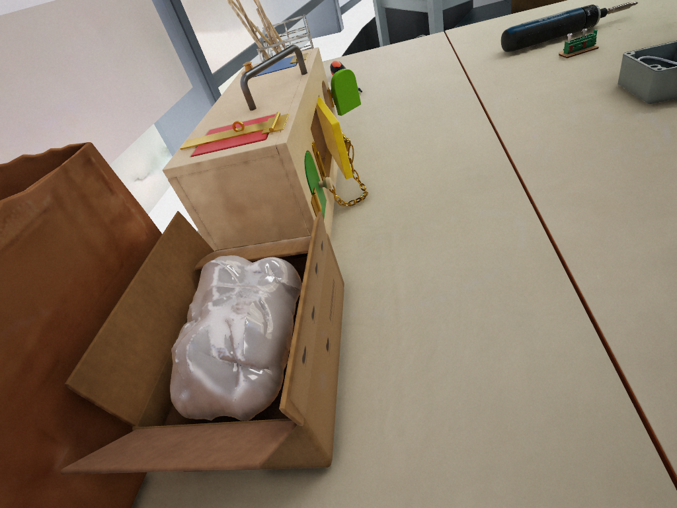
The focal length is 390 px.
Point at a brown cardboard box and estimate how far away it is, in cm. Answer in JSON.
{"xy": [139, 338], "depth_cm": 24.4}
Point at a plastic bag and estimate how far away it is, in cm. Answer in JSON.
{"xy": [229, 380], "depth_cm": 21.2}
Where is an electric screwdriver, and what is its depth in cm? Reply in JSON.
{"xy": [537, 32], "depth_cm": 67.8}
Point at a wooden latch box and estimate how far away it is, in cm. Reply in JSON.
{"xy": [265, 122], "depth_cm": 35.1}
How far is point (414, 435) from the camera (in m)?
0.244
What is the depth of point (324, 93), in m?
0.552
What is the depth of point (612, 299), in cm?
28.2
